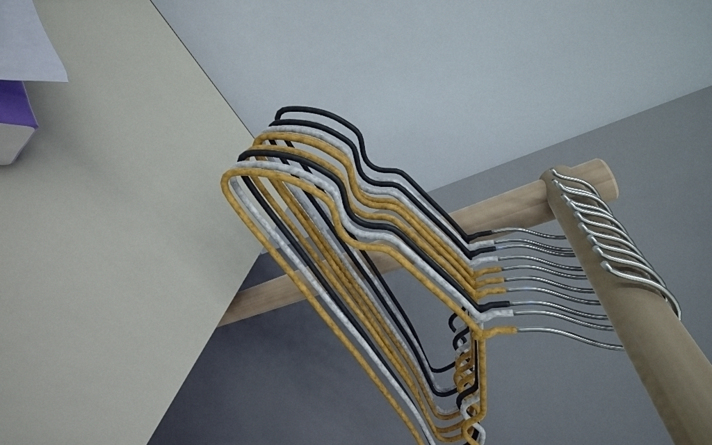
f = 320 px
How far apart, point to point, are the mustard-yellow hanger @ <452, 261> and point <397, 288>? The distance is about 0.279 meters.
What's the distance to the white hanger @ <436, 277> from the camera position? The camera is 0.188 meters from the white hanger @ <436, 277>.
Let me know how far beyond point <624, 290> the mustard-yellow hanger @ <452, 261> sits along the viewing direction. Just about 0.055 meters.
Camera-to-black hanger @ <493, 249> range? Around 0.230 meters.
What's the distance to point <536, 53> from the camera position? Around 0.345 meters.
Say the depth of point <397, 288>. I'd estimate 0.480 meters.
Find the real distance, not the image one, between the black hanger @ <493, 249> and the white hanger @ <436, 277>. About 0.067 meters apart.
